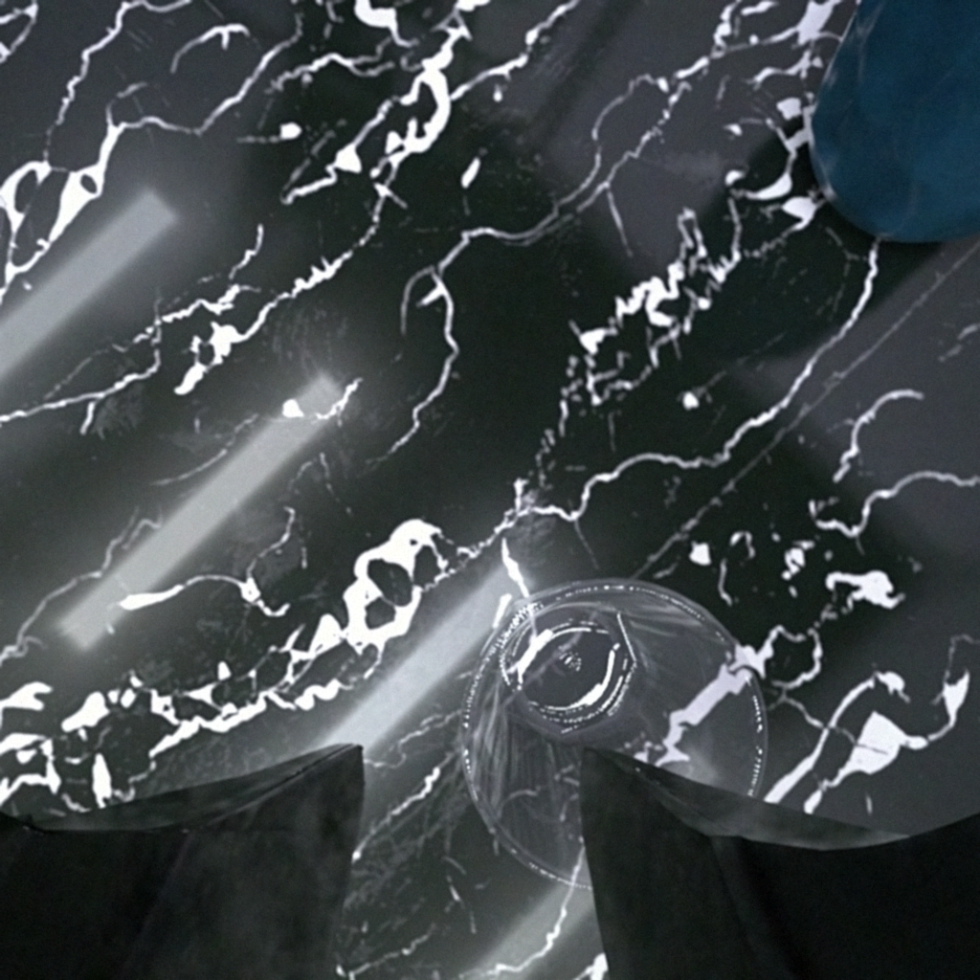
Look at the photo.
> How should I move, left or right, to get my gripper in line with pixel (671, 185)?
Right
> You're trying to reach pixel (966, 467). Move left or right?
Right
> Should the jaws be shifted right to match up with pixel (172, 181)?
No
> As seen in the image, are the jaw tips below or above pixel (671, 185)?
Below
